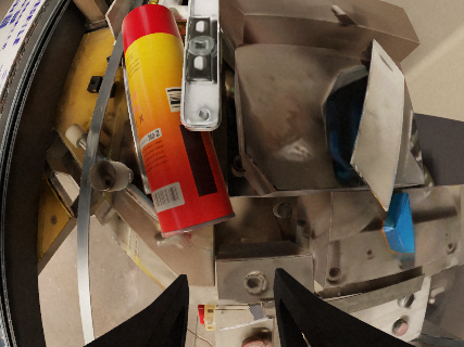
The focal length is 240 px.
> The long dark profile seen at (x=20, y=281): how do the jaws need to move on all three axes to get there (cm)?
Left by 25.1 centimeters, down by 10.5 centimeters and forward by 5.7 centimeters.
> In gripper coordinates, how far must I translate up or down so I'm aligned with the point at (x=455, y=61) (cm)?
Up by 13.8 centimeters.
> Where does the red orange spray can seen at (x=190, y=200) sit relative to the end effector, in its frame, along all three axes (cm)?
Left by 2.8 centimeters, up by 0.9 centimeters and forward by 7.3 centimeters.
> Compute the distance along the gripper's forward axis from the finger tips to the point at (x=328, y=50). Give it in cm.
Roughly 10.2 centimeters.
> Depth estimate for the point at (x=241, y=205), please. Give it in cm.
Roughly 27.7 centimeters.
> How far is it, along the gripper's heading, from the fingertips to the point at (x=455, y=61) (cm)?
Roughly 6.0 centimeters.
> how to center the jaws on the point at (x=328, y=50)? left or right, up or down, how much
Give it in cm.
Right by 8.1 centimeters and up by 12.5 centimeters.
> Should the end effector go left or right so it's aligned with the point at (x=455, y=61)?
Right.
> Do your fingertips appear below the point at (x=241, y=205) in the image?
Yes.
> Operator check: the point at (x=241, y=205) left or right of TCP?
Right.
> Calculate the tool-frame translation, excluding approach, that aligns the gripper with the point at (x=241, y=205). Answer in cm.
Right by 1.8 centimeters and down by 4.2 centimeters.
